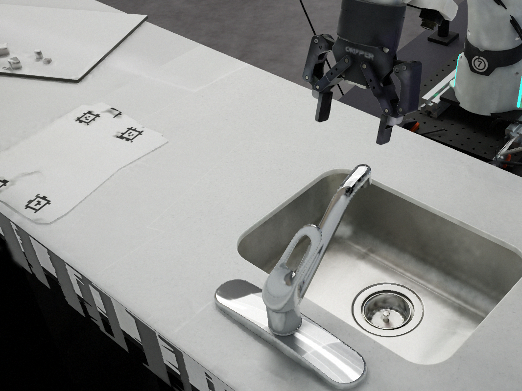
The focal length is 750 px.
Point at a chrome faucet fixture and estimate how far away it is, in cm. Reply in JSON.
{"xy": [247, 298], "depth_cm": 102.8}
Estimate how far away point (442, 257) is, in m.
1.23
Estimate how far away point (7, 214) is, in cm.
106.5
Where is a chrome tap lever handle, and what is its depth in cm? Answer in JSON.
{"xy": [280, 283], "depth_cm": 92.1}
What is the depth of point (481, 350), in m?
0.96
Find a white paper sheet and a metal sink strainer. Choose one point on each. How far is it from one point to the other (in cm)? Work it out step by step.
White paper sheet: pixel (83, 147), depth ~ 135.9 cm
Metal sink strainer: pixel (382, 312), depth ~ 124.9 cm
Gap in the image plane ~ 60.4 cm
Depth gap = 135.9 - 124.9 = 11.0 cm
Distance = sqrt(gap in the image plane**2 + depth gap**2) = sqrt(60.4**2 + 11.0**2) = 61.4 cm
